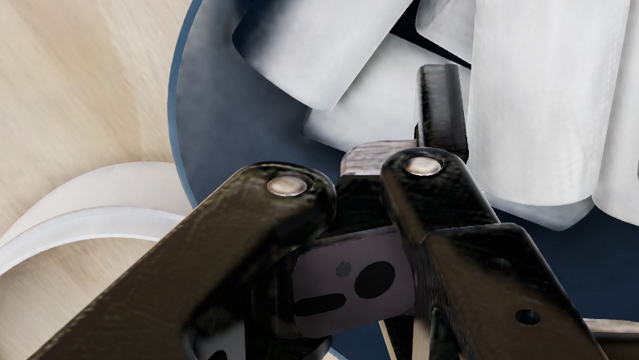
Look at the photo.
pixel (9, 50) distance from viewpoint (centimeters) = 26.6
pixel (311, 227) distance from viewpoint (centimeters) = 11.6
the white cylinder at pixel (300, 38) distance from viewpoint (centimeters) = 20.5
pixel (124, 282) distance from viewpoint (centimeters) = 10.1
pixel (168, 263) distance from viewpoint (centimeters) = 10.4
